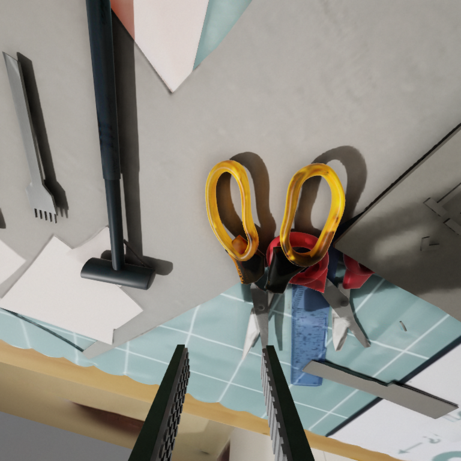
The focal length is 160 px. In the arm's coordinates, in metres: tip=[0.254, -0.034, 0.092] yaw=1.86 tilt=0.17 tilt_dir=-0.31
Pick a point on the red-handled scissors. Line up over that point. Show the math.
Red-handled scissors: pixel (342, 307)
Where the gripper would land: (231, 307)
Gap right in the picture ≈ 0.087 m
Gap up in the picture ≈ 0.015 m
Picture right, in the arm's axes = (cos(yaw), sin(yaw)) = (cos(1.86), sin(1.86)) = (-0.285, 0.958)
Picture up, in the arm's axes = (-sin(yaw), cos(yaw)) = (-0.958, -0.285)
Move = gap right × picture right + gap up × picture up = 0.087 × (-0.285, 0.958) + 0.015 × (-0.958, -0.285) = (-0.039, 0.079) m
Target = tip + move = (0.254, -0.034) + (-0.039, 0.079) = (0.215, 0.045) m
Length of the move = √((-0.039)² + 0.079²) = 0.088 m
Lined up to begin with (within 0.02 m)? 0.088 ≥ 0.02, so no
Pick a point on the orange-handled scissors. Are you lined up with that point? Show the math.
Orange-handled scissors: pixel (246, 270)
Where the gripper would land: (231, 307)
Gap right in the picture ≈ 0.011 m
Gap up in the picture ≈ 0.052 m
Picture right, in the arm's axes = (cos(yaw), sin(yaw)) = (cos(1.86), sin(1.86)) = (-0.285, 0.958)
Picture up, in the arm's axes = (-sin(yaw), cos(yaw)) = (-0.958, -0.285)
Move = gap right × picture right + gap up × picture up = 0.011 × (-0.285, 0.958) + 0.052 × (-0.958, -0.285) = (-0.053, -0.004) m
Target = tip + move = (0.254, -0.034) + (-0.053, -0.004) = (0.201, -0.038) m
Length of the move = √((-0.053)² + (-0.004)²) = 0.053 m
Lined up (within 0.02 m)? 0.053 ≥ 0.02, so no
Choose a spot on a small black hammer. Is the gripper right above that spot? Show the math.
Small black hammer: pixel (105, 267)
Where the gripper would land: (231, 307)
Gap right in the picture ≈ -0.093 m
Gap up in the picture ≈ 0.046 m
Picture right, in the arm's axes = (cos(yaw), sin(yaw)) = (cos(1.86), sin(1.86)) = (-0.285, 0.958)
Picture up, in the arm's axes = (-sin(yaw), cos(yaw)) = (-0.958, -0.285)
Move = gap right × picture right + gap up × picture up = -0.093 × (-0.285, 0.958) + 0.046 × (-0.958, -0.285) = (-0.018, -0.102) m
Target = tip + move = (0.254, -0.034) + (-0.018, -0.102) = (0.236, -0.136) m
Length of the move = √((-0.018)² + (-0.102)²) = 0.104 m
Lined up (within 0.02 m)? 0.104 ≥ 0.02, so no
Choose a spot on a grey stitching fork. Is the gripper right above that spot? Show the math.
Grey stitching fork: pixel (44, 201)
Where the gripper would land: (231, 307)
Gap right in the picture ≈ -0.131 m
Gap up in the picture ≈ 0.092 m
Picture right, in the arm's axes = (cos(yaw), sin(yaw)) = (cos(1.86), sin(1.86)) = (-0.285, 0.958)
Picture up, in the arm's axes = (-sin(yaw), cos(yaw)) = (-0.958, -0.285)
Move = gap right × picture right + gap up × picture up = -0.131 × (-0.285, 0.958) + 0.092 × (-0.958, -0.285) = (-0.051, -0.152) m
Target = tip + move = (0.254, -0.034) + (-0.051, -0.152) = (0.203, -0.186) m
Length of the move = √((-0.051)² + (-0.152)²) = 0.160 m
Lined up (within 0.02 m)? 0.160 ≥ 0.02, so no
